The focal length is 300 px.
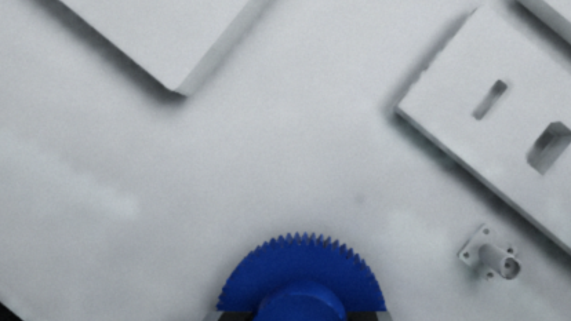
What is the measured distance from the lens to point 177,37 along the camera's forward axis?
0.11m

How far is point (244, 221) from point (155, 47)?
72mm

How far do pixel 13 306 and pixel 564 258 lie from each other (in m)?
0.22

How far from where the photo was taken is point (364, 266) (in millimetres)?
108

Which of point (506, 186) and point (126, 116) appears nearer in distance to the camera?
point (506, 186)

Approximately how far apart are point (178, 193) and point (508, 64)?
13.7 cm

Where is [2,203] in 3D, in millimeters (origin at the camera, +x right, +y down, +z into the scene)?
(-112, 17, 140)

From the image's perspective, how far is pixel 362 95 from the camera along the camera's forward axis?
11.6cm

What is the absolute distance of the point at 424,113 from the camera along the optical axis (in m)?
0.10

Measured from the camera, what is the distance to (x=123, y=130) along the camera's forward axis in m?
0.13

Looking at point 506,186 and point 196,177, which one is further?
point 196,177

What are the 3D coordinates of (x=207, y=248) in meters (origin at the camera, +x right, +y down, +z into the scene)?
(-0.030, 0.035, 0.128)

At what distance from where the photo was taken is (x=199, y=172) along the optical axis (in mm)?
127

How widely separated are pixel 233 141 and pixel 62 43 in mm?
79

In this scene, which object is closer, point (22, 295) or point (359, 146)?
point (359, 146)

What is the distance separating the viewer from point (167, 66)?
0.11 meters

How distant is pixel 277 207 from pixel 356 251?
0.119 feet

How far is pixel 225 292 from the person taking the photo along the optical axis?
0.11m

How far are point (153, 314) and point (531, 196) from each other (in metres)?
0.15

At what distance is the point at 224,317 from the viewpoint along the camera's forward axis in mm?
104

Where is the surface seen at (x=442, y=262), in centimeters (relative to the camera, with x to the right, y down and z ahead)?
(6.4, 4.1, 11.4)
